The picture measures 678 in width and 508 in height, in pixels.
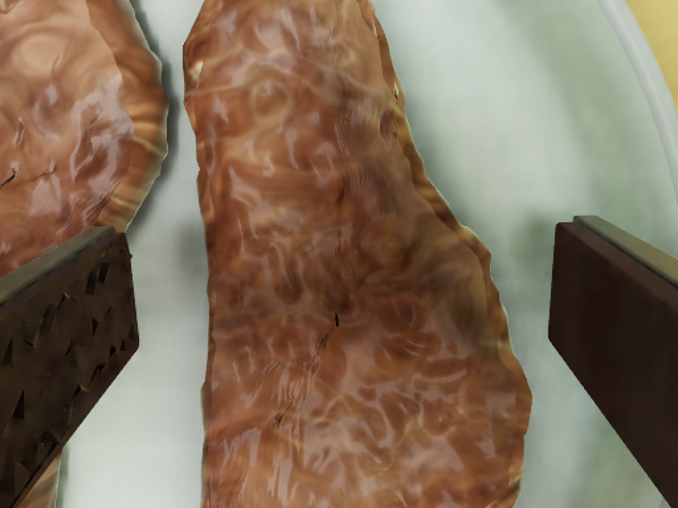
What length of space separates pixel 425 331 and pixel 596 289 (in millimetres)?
43

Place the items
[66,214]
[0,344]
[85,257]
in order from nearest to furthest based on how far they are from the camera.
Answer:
[0,344] → [85,257] → [66,214]

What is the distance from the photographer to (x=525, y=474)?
12.4 cm

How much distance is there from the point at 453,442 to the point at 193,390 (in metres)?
0.055

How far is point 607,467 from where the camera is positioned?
11.7cm

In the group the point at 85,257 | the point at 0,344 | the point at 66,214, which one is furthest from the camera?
the point at 66,214

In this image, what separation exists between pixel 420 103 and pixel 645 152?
0.146ft

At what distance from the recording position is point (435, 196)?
118mm

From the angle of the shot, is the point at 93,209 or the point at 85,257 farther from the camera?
the point at 93,209

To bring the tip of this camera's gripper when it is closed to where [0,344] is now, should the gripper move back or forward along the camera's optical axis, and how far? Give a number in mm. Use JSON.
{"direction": "back", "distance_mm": 36}

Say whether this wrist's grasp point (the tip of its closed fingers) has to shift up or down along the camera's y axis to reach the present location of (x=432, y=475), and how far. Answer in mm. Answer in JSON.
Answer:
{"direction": "down", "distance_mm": 37}

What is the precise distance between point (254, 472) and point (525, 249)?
0.069 m

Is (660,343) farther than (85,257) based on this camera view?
No

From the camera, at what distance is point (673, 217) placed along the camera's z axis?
0.340 feet

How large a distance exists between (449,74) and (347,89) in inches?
0.99

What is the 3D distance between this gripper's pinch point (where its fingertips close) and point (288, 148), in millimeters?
33

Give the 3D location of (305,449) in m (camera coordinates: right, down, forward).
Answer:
(-0.006, 0.037, 0.117)

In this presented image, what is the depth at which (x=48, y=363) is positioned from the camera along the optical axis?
0.071 metres

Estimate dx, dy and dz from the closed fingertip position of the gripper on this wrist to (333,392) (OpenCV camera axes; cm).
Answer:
(-0.2, 2.1, 1.9)

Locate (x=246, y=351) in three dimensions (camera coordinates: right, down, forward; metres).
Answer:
(-0.017, 0.018, 0.119)

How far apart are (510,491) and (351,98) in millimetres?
80

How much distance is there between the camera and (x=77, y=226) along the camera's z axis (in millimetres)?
116

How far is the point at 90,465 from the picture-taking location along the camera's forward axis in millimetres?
134

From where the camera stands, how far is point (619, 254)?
0.077 meters

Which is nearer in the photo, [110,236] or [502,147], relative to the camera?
[110,236]

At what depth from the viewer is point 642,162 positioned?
0.349 feet

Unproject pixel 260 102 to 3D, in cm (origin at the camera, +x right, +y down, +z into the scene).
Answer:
(-1.5, -2.8, 11.7)
